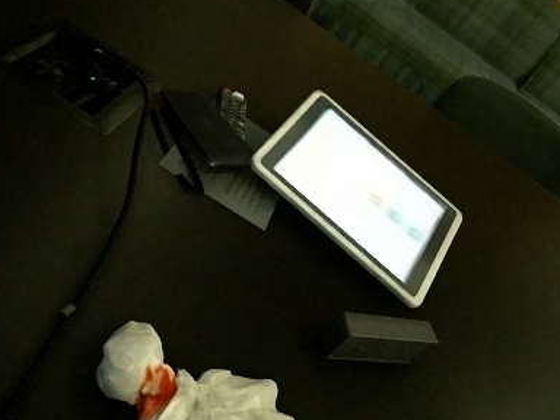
The black cable at 3,419 appears at a camera distance of 0.371 m.
The rectangular block at 394,343 appears at a camera distance of 0.577 m.
The tablet at 337,161 appears at a camera distance of 0.719 m.
The point at 541,317 appears at a camera distance of 0.864 m.
The point at 460,174 appears at a camera distance of 1.059 m.
The point at 489,289 appears at a camera distance of 0.835 m.
